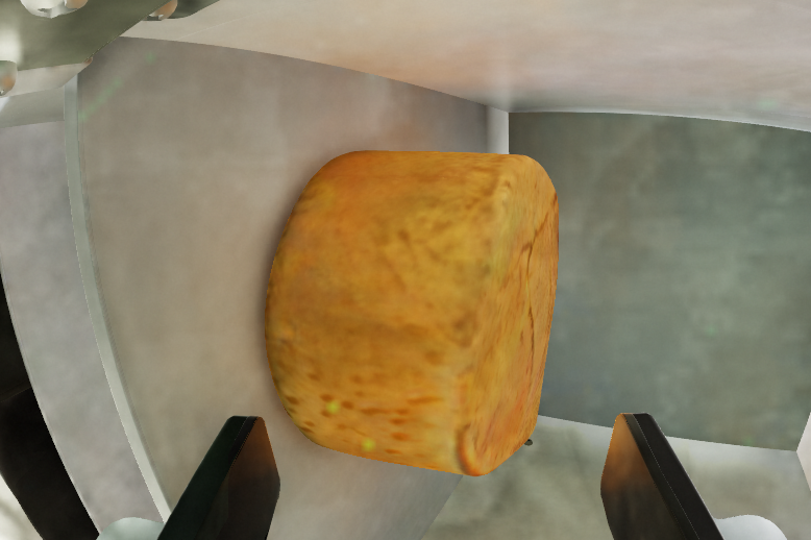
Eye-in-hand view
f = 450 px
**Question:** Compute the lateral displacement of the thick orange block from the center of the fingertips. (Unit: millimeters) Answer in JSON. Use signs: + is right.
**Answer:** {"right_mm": -18}

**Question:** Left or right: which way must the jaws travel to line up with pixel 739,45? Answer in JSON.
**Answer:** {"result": "right"}

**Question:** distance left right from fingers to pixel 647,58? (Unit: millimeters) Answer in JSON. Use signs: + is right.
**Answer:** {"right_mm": 61}

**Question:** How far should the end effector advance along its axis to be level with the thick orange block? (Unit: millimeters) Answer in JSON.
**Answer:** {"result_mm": 27}

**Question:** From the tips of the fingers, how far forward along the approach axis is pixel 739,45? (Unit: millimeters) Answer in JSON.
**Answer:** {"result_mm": 27}

